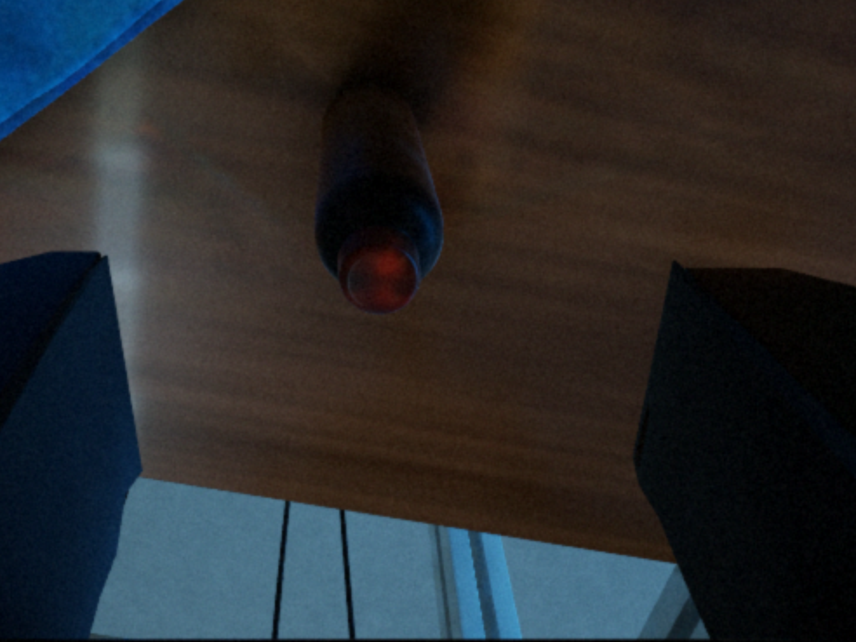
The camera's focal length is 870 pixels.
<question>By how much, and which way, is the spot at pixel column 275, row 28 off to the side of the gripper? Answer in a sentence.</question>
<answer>The lateral shift required before the jaws line up with the spot at pixel column 275, row 28 is 0.016 m to the left.</answer>
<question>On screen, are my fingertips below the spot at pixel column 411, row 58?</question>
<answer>Yes.</answer>
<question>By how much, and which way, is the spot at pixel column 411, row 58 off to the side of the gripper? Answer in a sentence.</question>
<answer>The lateral shift required before the jaws line up with the spot at pixel column 411, row 58 is 0.007 m to the right.</answer>
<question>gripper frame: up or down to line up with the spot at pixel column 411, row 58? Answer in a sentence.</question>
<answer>In the gripper frame, the vertical direction toward the spot at pixel column 411, row 58 is up.</answer>
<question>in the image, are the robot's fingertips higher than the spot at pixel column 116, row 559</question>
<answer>Yes.</answer>
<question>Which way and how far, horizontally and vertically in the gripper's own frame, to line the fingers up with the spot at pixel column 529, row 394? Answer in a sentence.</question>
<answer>To center the spot at pixel column 529, row 394 on the tool axis, the gripper moves 0.034 m to the right and 0.056 m down.</answer>
